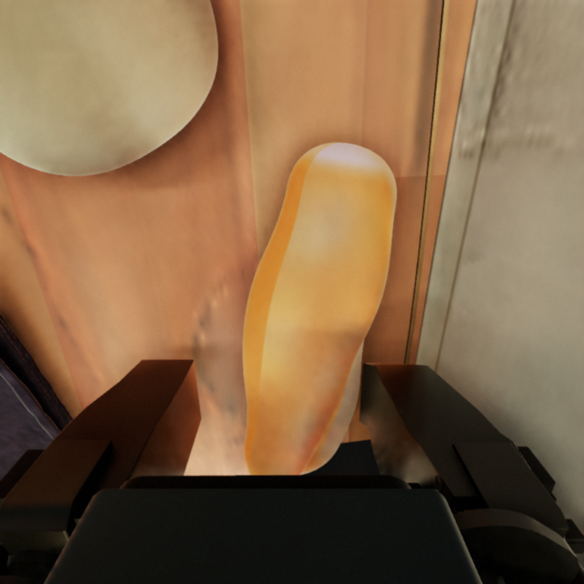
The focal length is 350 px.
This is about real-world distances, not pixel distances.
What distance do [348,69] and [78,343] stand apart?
0.106m

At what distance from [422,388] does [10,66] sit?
9.6 centimetres

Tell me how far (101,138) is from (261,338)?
0.052 m

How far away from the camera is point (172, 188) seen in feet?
0.298

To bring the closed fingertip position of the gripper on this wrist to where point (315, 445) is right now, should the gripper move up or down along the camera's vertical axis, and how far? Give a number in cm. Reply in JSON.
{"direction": "down", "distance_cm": 1.7}

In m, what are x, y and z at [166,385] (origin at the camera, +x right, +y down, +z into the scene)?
(-0.030, 0.023, 0.083)

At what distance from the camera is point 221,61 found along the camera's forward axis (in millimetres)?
82

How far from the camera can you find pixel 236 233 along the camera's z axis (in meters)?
0.098

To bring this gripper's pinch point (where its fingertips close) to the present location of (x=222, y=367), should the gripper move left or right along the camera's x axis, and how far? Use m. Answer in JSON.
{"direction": "left", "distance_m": 0.020}

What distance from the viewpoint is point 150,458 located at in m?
0.068

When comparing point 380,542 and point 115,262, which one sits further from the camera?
point 115,262

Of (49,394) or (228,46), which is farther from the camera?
(49,394)

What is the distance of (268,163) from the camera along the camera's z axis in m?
0.092

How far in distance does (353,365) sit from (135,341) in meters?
0.066

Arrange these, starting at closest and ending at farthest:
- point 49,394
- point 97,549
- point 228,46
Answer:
point 97,549
point 228,46
point 49,394

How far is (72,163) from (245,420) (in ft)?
0.312

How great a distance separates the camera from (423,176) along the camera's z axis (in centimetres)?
10.0

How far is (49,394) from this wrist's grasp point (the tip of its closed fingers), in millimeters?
71

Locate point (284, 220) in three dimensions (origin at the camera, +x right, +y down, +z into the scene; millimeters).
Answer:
(-2, -16, 79)

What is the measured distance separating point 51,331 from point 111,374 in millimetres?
21

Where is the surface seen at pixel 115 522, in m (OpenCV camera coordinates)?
(-0.013, 0.016, 0.025)

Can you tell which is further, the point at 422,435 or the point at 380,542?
the point at 422,435

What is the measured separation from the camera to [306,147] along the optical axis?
92mm

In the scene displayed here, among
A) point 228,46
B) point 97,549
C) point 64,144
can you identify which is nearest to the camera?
point 97,549

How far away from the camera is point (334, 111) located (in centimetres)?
9.0

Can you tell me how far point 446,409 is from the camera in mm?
74

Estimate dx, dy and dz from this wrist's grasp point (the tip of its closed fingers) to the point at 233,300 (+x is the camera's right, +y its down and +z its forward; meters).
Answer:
(-0.015, -0.022, 0.003)
